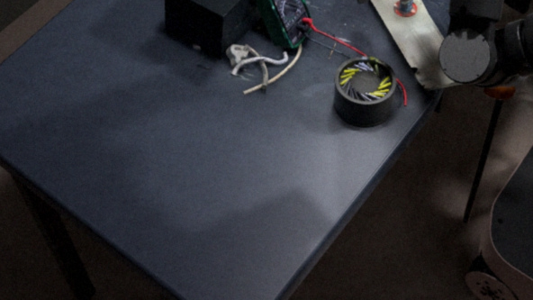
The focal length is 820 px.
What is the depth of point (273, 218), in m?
1.339
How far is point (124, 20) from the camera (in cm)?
165.9
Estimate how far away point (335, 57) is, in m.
1.548
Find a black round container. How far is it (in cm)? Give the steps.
Position in the image: (370, 98)
Edge pixels: (363, 127), (366, 56)
Size in the image = sqrt((366 - 363)^2 + (127 - 56)^2) = 71 px
Physical size: about 12.4 cm
Distance from the camera = focal length * physical size / size in the image = 820 * 12.4 / 71 = 143.2 cm
